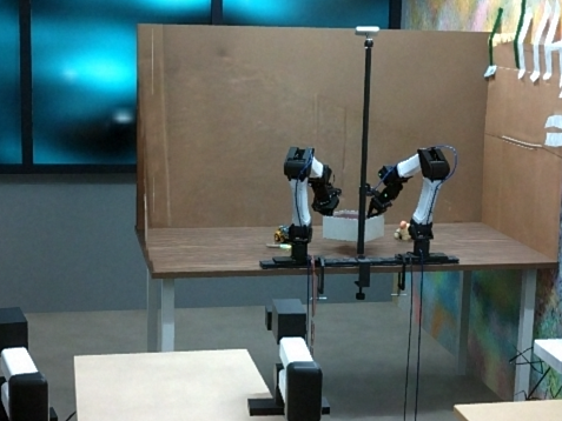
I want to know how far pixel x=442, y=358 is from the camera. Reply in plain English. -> Close to 5.50 m.
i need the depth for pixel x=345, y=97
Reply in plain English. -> I'd estimate 4.87 m.
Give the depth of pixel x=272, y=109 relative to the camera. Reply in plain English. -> About 4.81 m.
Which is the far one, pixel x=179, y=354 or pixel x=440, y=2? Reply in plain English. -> Pixel x=440, y=2.
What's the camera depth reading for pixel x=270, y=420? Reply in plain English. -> It's roughly 2.63 m from the lens.
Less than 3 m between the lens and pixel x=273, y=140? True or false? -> false
